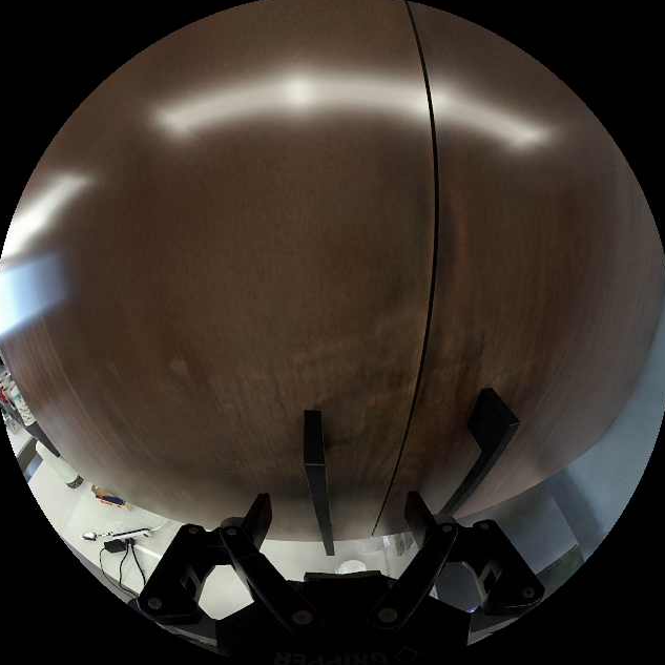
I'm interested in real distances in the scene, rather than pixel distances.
### How distant is the spot at pixel x=154, y=424 from the spot at pixel x=391, y=144? Use a full sentence.
The 3D distance between the spot at pixel x=391, y=144 and the spot at pixel x=154, y=424 comes to 21.3 cm.

### Give me the range from the camera to the spot at pixel x=224, y=555. Use a full sentence.
The range from the camera to the spot at pixel x=224, y=555 is 6.5 cm.

### What's the camera depth reading for the spot at pixel x=124, y=372? Use a full sentence.
The spot at pixel x=124, y=372 lies at roughly 10.7 cm from the camera.

### Which would the camera see as farther away: the spot at pixel x=154, y=424 or the spot at pixel x=158, y=359? Use a full sentence.
Out of the spot at pixel x=154, y=424 and the spot at pixel x=158, y=359, the one further from the camera is the spot at pixel x=154, y=424.

### What's the camera's distance to the spot at pixel x=479, y=390? Use a full sentence.
The spot at pixel x=479, y=390 is at a depth of 12.1 cm.

### Estimate depth: the spot at pixel x=391, y=144. Use a full sentence.
Seen from the camera, the spot at pixel x=391, y=144 lies at a depth of 6.9 cm.

### Where along the depth axis is the spot at pixel x=208, y=175, counting from the camera? Use a full sentence.
In camera coordinates, the spot at pixel x=208, y=175 has a depth of 7.0 cm.

